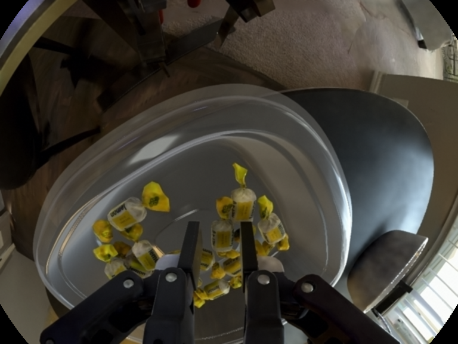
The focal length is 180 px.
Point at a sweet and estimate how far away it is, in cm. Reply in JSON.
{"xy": [223, 231], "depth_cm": 11.0}
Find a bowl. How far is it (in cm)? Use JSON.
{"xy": [367, 272], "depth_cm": 17.1}
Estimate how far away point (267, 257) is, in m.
0.08
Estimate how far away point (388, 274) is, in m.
0.14
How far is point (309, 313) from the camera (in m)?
0.06
